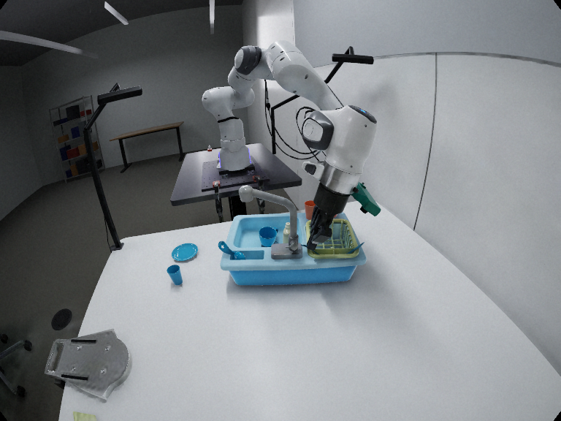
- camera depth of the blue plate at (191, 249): 80cm
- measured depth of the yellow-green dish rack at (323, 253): 63cm
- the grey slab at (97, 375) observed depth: 33cm
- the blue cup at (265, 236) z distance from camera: 79cm
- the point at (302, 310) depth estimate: 57cm
